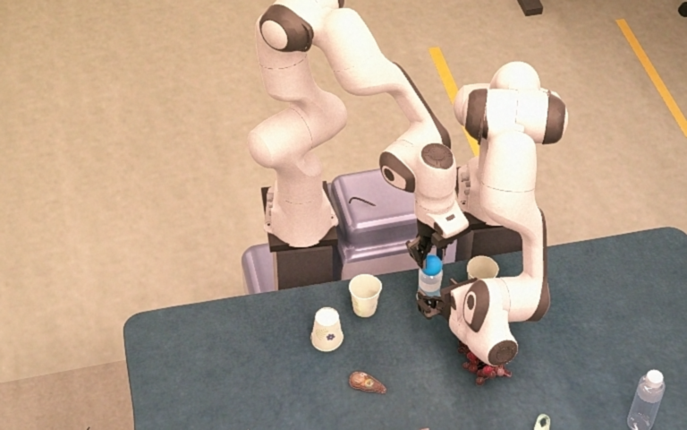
**Question:** With the gripper opened to 0.05 meters, will the paper cup at x=328, y=328 fit between the fingers? Write 1 for yes and 0 for no.
**Answer:** 0

**Question:** Give me the range from the camera to the correction tape at x=366, y=382. [metres]
**Answer:** 2.83 meters

**Question:** What is the real-world size of the paper cup at x=328, y=328 at its longest? [metres]
**Answer:** 0.10 meters

**Question:** Could you estimate how far the clear bottle at x=650, y=400 is from the camera? [metres]
**Answer:** 2.67 meters

